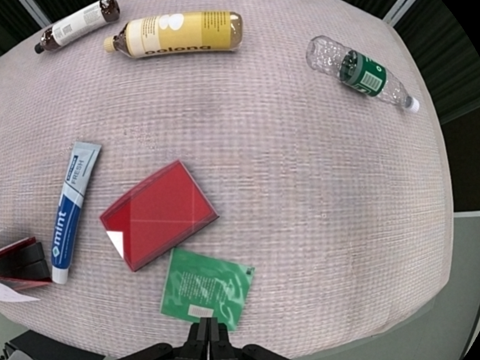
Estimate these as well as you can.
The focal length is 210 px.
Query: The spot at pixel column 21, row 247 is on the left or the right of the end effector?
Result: Left!
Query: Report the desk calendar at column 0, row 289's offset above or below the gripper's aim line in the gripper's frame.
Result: Just 17 mm down.
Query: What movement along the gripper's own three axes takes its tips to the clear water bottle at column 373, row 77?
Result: 236 mm right, 282 mm up and 36 mm forward in the hand's frame.
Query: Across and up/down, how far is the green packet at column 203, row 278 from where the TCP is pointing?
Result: About 8 mm left and 19 mm up.
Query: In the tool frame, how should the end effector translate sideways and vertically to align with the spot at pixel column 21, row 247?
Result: To center the spot at pixel column 21, row 247 on the tool axis, the gripper moves 319 mm left and 28 mm up.
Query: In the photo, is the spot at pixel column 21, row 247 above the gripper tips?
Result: Yes.
